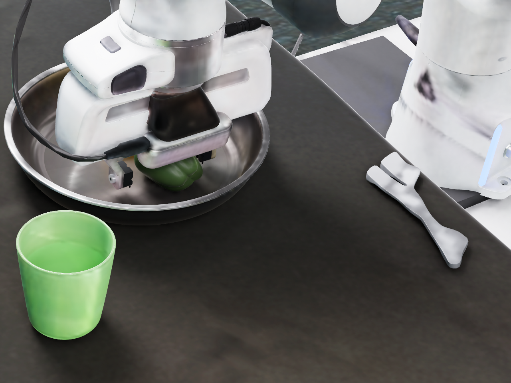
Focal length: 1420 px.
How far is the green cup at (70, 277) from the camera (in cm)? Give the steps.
Actual span ≈ 10.0 cm
Opposite edges: (60, 210), (80, 337)
Span in the image = sqrt((80 - 60)^2 + (337 - 210)^2) = 129 px
Distance from the camera = focal length * actual span / span in the image = 1420 * 10.0 / 129 = 110.1 cm
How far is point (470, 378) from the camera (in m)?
1.127
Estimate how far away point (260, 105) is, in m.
1.273
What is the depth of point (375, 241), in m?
1.249
